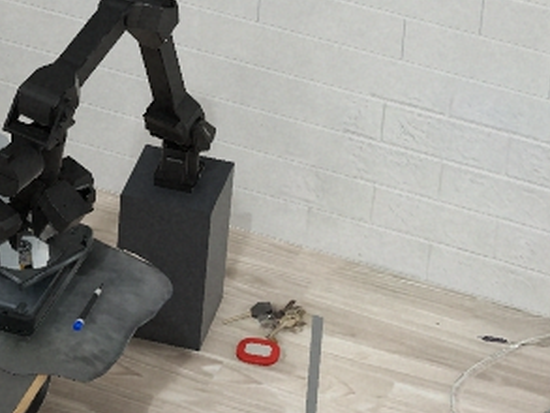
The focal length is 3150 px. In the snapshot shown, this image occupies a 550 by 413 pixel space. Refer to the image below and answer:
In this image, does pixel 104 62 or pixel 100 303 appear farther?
pixel 104 62

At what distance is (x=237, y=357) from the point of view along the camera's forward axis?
4.798 m

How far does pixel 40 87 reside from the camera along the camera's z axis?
4.240 meters

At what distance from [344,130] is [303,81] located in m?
0.101

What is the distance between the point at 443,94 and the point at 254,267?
17.71 inches

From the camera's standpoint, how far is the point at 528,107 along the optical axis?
4.718 m

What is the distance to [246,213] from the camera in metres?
5.040

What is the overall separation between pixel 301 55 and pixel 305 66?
2.0 centimetres

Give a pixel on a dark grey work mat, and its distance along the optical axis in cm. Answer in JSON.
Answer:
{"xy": [115, 321], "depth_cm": 443.8}

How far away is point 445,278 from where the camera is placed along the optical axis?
495.8 cm

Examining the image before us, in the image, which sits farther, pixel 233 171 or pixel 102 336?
pixel 233 171

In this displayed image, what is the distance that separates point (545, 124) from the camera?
4723 mm

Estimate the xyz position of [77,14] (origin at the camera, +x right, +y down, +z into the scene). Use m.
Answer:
(-0.310, -0.302, 4.948)

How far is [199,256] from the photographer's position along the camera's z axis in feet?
15.433

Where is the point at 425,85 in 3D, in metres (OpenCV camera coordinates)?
(0.227, -0.183, 4.768)

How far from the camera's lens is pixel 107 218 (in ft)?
16.629

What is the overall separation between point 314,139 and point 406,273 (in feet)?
0.875

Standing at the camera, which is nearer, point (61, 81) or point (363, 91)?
point (61, 81)
